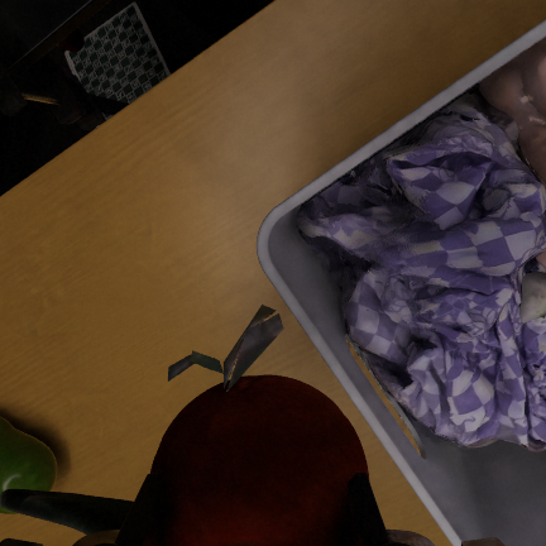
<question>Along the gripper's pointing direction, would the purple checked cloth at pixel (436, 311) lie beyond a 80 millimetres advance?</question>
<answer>yes</answer>
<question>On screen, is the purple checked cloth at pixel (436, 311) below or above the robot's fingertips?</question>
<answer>above</answer>
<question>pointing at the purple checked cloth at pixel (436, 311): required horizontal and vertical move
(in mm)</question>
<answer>right: 98, then up: 31</answer>
